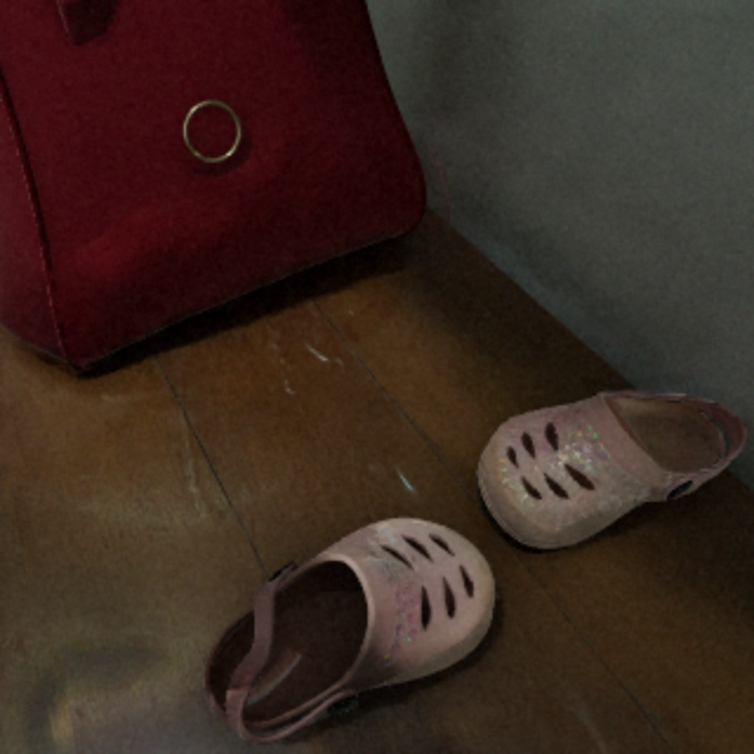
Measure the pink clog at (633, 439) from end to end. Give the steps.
True size ≈ 15.9 cm
Edges: (482, 508), (716, 402)
Size in pixels = √((716 − 482)² + (508 − 402)²) = 257 px
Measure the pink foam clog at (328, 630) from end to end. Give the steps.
True size ≈ 15.3 cm
Edges: (205, 685), (487, 561)
Size in pixels = √((487 − 205)² + (685 − 561)²) = 308 px
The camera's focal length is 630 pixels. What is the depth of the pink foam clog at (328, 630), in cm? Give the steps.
Distance = focal length × true size ÷ size in pixels = 630 × 15.3 ÷ 308 = 31.3 cm
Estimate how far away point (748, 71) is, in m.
0.330
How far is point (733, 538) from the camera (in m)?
0.368
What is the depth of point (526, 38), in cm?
45.4
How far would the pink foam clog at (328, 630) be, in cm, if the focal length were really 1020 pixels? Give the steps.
Distance = focal length × true size ÷ size in pixels = 1020 × 15.3 ÷ 308 = 50.7 cm
